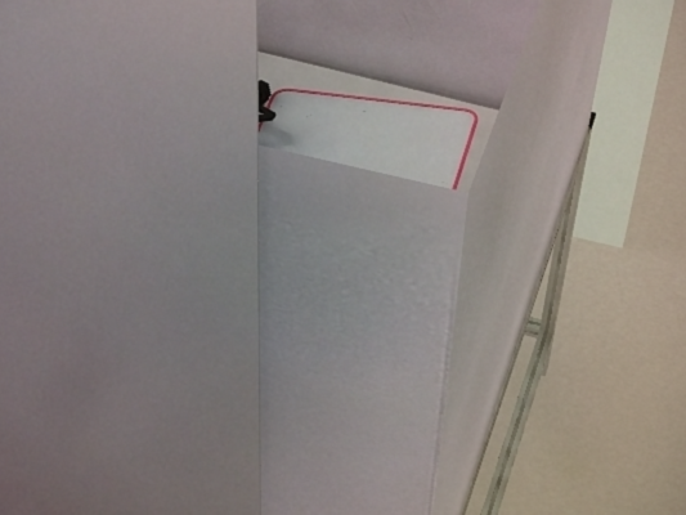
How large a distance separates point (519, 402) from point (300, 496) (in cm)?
134.8

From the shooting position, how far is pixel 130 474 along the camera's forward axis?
2.455 meters

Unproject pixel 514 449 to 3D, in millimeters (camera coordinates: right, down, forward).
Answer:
(342, 385, 3619)

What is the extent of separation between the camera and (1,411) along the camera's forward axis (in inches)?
96.13

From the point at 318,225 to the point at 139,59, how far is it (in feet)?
0.953

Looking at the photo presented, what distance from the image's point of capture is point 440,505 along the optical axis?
7.986 feet

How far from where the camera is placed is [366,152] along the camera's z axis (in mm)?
2901

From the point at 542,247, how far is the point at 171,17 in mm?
1361

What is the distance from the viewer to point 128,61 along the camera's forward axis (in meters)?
1.879

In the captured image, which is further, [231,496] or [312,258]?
[231,496]

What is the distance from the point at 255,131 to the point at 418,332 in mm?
351

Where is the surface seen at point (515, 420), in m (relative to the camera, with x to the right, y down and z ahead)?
(0.350, 0.330, 3.669)

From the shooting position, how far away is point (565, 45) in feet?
8.395

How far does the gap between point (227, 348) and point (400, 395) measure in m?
0.219

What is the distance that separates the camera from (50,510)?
8.501 ft

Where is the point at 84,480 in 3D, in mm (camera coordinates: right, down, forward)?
(-359, 310, 2505)

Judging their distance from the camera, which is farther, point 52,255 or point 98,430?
point 98,430

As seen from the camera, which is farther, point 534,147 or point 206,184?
point 534,147

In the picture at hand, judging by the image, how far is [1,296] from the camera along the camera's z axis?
2.251 m

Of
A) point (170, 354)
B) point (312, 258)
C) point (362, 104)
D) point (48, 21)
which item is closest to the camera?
point (48, 21)

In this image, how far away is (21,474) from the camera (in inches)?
100.19

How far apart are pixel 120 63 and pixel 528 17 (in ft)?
4.820

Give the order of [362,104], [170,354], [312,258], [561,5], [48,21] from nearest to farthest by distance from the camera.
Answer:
[48,21]
[312,258]
[170,354]
[561,5]
[362,104]
